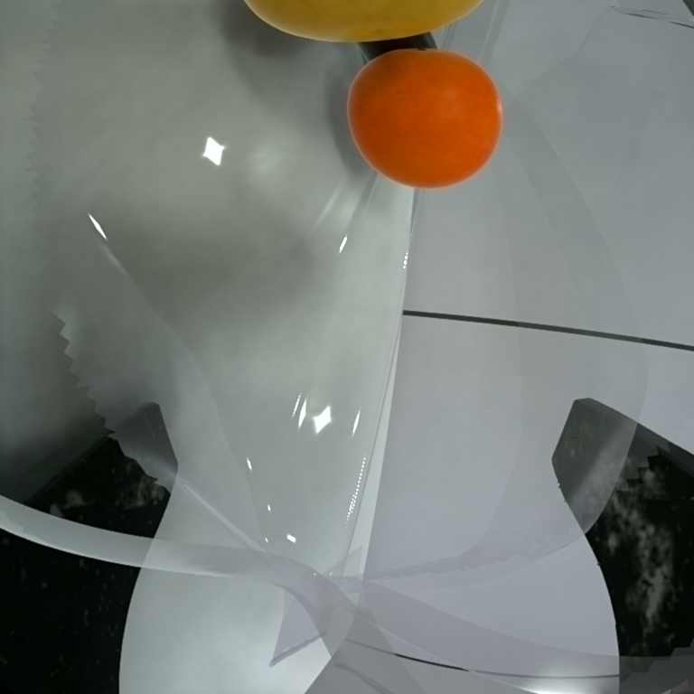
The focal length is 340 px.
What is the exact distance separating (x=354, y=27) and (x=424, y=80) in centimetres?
5.5

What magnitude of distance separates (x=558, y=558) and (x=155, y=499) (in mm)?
349

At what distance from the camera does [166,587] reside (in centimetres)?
8.4

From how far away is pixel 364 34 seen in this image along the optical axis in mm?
71

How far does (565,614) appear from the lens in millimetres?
228

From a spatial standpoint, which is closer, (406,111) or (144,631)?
(144,631)

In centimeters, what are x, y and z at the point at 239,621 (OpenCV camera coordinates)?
(-5.1, 13.1, 12.0)

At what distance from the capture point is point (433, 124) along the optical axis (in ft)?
0.373

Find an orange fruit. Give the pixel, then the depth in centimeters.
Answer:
[398,122], 11.7 centimeters

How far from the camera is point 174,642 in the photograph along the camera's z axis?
83mm

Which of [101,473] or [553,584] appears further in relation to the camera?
[553,584]

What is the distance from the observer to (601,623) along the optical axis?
207 millimetres

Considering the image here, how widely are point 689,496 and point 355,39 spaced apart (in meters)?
0.139

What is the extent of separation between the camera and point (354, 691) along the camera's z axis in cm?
27.0

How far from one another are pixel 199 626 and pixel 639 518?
15.1 centimetres

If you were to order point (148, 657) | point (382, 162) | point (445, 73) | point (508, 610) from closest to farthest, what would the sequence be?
point (148, 657) < point (445, 73) < point (382, 162) < point (508, 610)

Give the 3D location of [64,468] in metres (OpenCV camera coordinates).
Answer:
(-0.047, 0.020, 0.041)

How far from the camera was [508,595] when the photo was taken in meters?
0.256
